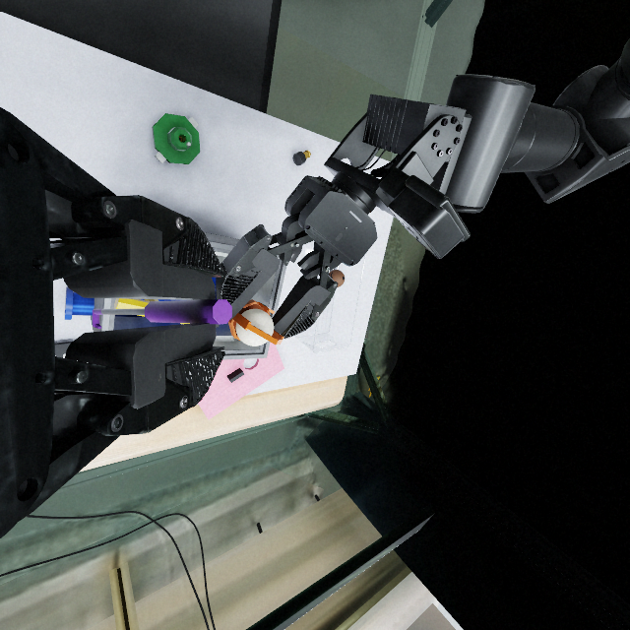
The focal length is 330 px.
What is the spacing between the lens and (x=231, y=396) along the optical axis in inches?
24.69

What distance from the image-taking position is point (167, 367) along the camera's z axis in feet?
0.445

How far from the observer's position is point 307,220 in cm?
28.8

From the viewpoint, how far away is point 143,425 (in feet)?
0.396

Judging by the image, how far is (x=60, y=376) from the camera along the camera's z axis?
0.285 ft

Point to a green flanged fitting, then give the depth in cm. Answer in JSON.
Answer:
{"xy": [177, 151], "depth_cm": 44.0}

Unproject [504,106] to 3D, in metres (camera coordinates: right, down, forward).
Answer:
(0.171, -0.188, 0.295)

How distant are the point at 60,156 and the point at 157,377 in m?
0.079

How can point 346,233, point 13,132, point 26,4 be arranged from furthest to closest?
point 26,4 > point 346,233 > point 13,132

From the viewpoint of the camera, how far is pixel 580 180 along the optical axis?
42.9 cm

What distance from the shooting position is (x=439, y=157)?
27.8 cm

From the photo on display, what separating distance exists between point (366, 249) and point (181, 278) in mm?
221

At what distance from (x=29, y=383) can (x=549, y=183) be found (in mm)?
587

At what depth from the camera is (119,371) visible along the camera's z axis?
0.108 metres

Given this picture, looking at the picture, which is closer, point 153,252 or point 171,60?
point 153,252

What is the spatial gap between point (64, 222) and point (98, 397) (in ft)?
0.195

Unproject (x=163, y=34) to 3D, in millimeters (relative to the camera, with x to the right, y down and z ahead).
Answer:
(-296, -548, 638)

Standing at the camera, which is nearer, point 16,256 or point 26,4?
point 16,256
